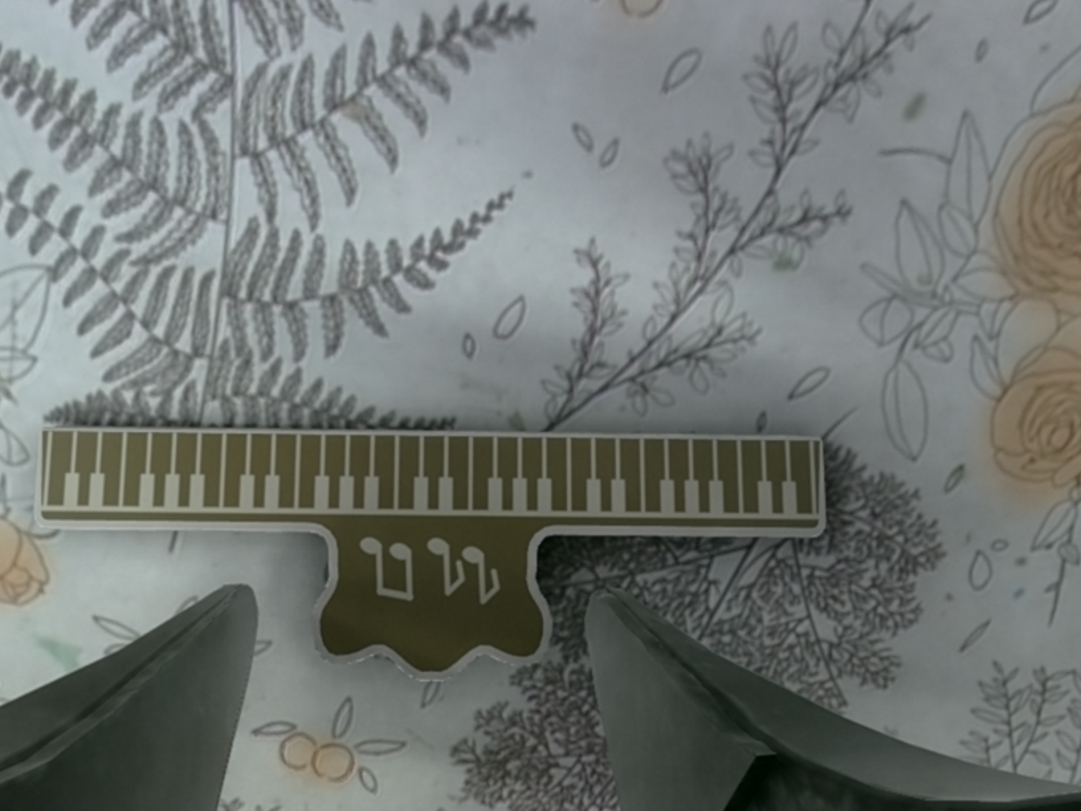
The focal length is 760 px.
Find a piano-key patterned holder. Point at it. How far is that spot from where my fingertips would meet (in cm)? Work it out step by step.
Where the fingertips would meet: pixel (420, 579), depth ~ 14.0 cm
Piano-key patterned holder: pixel (420, 509), depth ~ 14.3 cm
Ahead = object depth - fingertip depth = 14.3 - 14.0 = 0.3 cm
Right of the fingertips ~ 0.0 cm
Down from the fingertips ~ -1.3 cm
Straight-line distance = sqrt(ahead**2 + right**2 + down**2) = sqrt(0.3**2 + 0.0**2 + (-1.3)**2) = 1.3 cm
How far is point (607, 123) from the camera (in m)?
0.14
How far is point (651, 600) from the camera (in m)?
0.16
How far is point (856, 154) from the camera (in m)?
0.14
